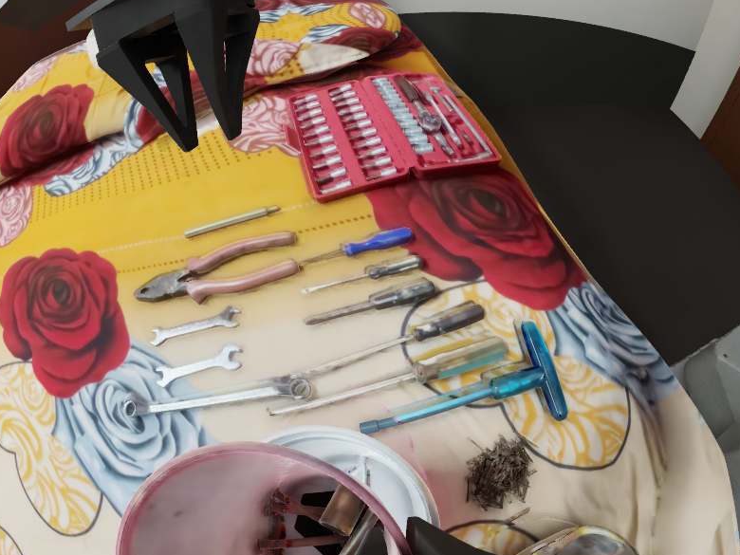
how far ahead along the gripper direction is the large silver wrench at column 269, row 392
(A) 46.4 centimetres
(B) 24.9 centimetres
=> B
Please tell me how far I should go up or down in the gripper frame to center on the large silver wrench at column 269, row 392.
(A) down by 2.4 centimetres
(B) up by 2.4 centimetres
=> A
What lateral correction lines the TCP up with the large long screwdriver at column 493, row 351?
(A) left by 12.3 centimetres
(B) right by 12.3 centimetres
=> B
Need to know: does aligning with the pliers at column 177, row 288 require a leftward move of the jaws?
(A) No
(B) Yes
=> B
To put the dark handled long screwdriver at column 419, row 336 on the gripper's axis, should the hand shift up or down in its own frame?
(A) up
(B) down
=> A
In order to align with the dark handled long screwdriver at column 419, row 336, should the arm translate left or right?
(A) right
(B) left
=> A
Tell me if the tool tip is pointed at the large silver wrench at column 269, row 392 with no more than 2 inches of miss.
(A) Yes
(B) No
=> B
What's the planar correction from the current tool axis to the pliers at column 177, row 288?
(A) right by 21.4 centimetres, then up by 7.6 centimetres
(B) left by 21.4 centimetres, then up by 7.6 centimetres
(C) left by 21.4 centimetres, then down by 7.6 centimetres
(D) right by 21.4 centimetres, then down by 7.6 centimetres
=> B
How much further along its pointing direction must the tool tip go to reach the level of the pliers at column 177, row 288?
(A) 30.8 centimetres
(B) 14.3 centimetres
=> A
